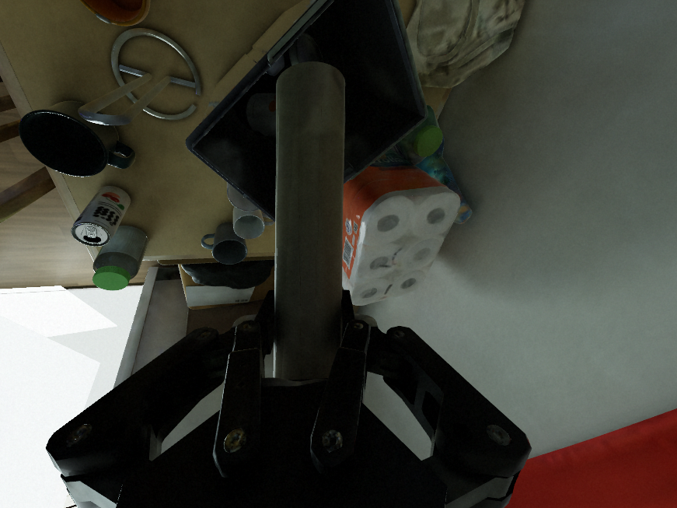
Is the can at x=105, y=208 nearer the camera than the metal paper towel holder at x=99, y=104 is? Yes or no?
no
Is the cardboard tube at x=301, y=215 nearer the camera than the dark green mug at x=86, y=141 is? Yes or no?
yes
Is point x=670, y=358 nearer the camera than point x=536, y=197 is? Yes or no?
yes
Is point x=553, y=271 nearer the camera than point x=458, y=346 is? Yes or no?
yes
